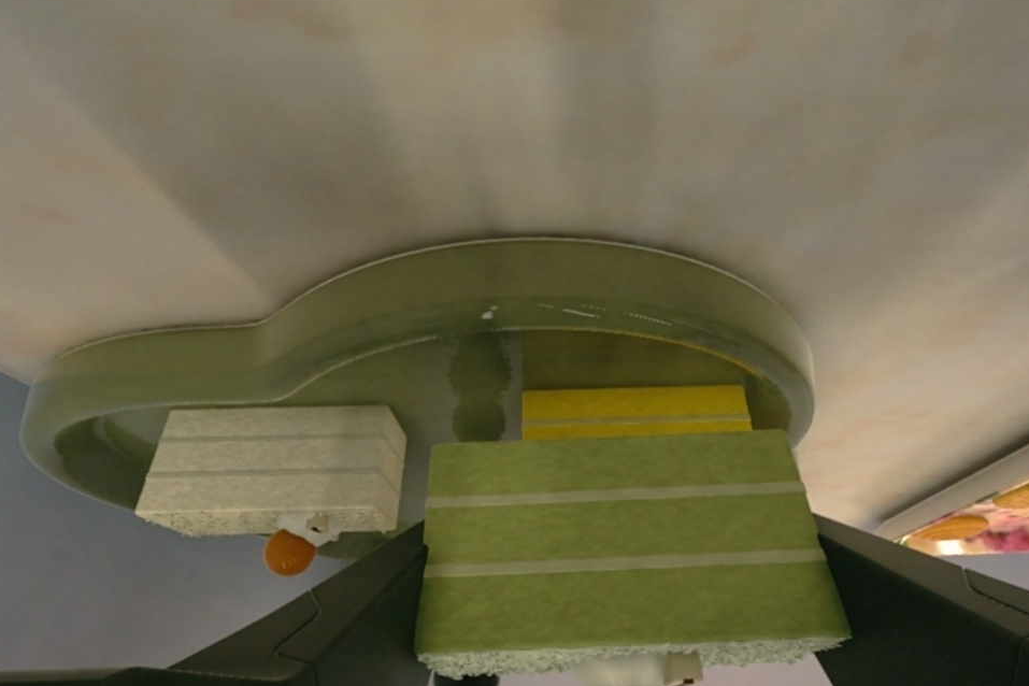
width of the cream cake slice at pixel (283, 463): 4.7 cm.
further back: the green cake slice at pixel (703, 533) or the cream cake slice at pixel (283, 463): The cream cake slice.
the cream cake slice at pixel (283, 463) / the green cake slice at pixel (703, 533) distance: 12.0 cm.
